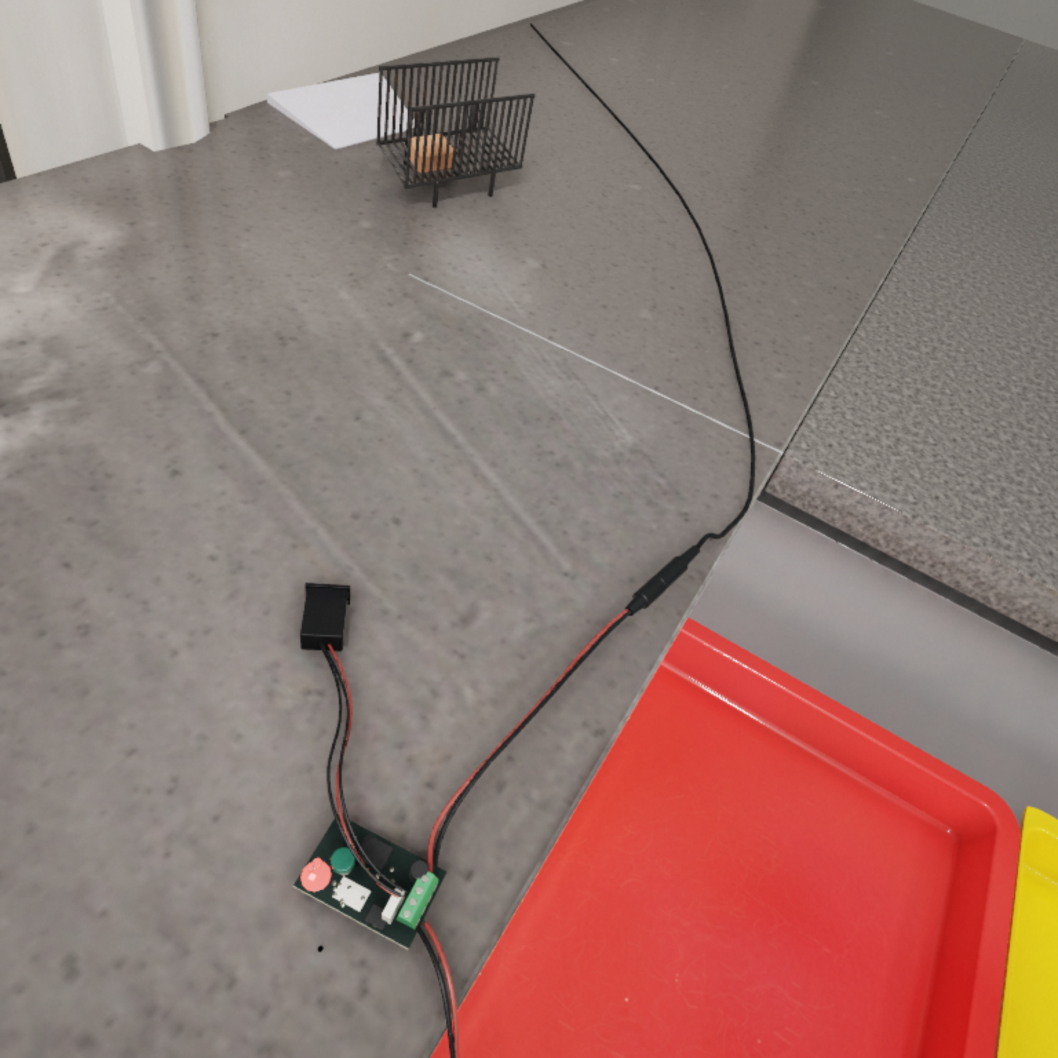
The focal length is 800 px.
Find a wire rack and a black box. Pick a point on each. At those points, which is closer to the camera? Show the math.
Wire rack: pixel (445, 105), depth ~ 61.4 cm
Black box: pixel (329, 628), depth ~ 36.5 cm
Comparison: 36.5 < 61.4
Closer to the camera: black box
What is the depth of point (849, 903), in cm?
43.1
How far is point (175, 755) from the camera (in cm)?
32.6
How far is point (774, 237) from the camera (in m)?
0.754
